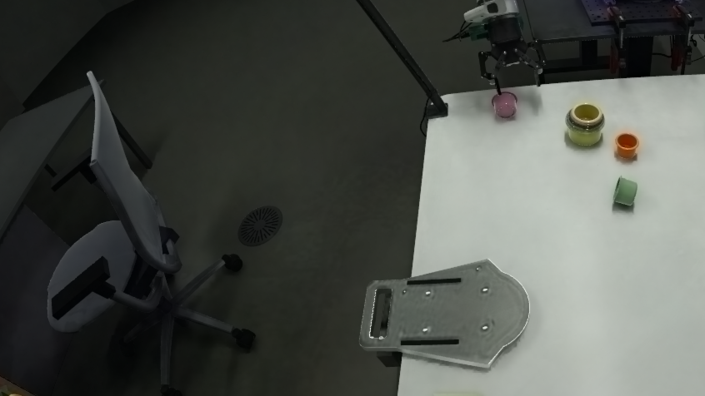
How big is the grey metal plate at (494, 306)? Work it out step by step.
Actual span ≈ 28.2 cm
Edge pixels: (363, 311), (529, 314)
Span in the image = sqrt((529 - 363)^2 + (314 - 311)^2) = 166 px
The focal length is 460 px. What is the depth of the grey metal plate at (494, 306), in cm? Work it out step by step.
Depth = focal length * actual span / span in the image = 460 * 28.2 / 166 = 78.1 cm
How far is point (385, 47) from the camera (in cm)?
259.7
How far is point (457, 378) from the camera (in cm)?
68.5
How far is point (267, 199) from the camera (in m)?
2.00
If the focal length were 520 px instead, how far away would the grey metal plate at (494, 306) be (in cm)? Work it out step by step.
Depth = focal length * actual span / span in the image = 520 * 28.2 / 166 = 88.3 cm
